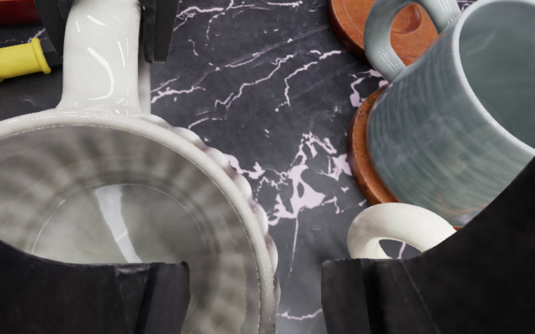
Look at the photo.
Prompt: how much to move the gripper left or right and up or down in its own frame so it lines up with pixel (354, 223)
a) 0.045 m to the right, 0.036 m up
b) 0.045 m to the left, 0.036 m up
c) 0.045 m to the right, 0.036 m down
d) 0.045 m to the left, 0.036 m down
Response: c

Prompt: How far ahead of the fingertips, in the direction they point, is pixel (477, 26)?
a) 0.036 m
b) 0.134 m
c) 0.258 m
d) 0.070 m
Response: b

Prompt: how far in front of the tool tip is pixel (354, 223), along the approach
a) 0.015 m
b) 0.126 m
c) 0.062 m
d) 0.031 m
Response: c

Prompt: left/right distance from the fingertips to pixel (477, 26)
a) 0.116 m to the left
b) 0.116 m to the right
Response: b

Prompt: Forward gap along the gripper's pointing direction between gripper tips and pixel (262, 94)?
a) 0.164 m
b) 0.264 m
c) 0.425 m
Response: a

